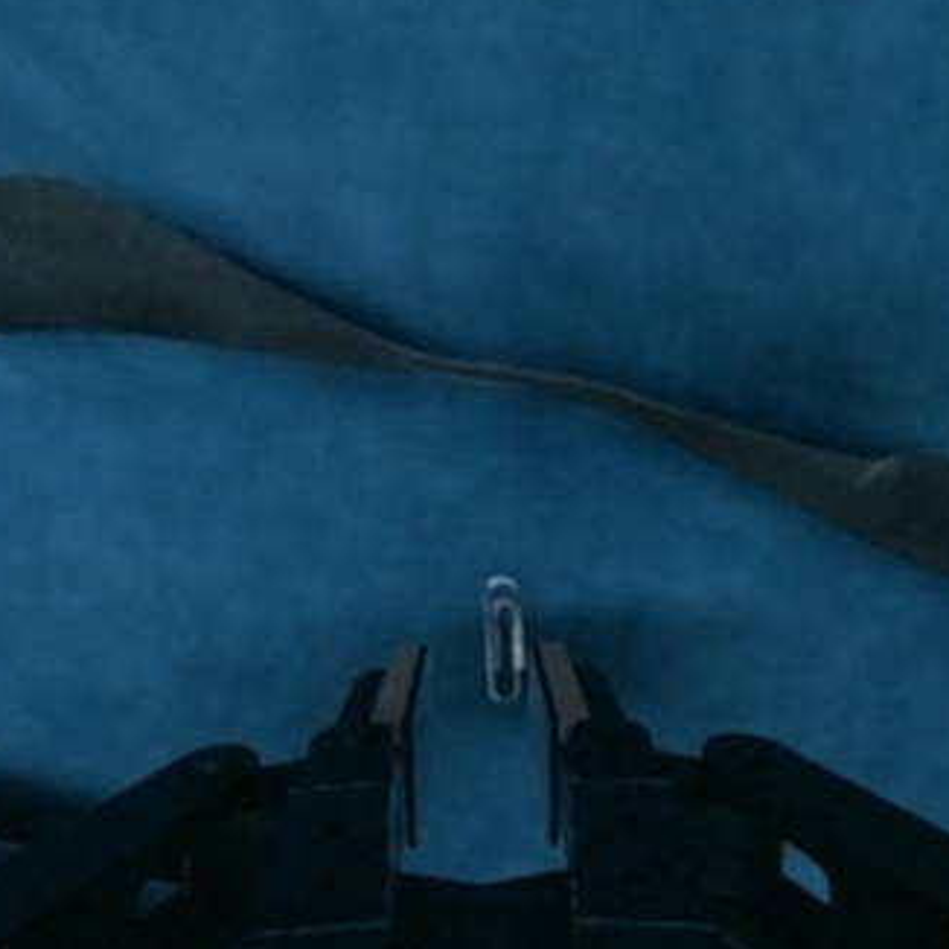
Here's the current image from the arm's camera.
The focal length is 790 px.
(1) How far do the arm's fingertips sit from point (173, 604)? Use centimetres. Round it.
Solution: about 7 centimetres
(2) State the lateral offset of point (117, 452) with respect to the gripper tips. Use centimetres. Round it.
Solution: left 8 centimetres
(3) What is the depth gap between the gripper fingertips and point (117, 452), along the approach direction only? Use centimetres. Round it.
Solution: about 3 centimetres
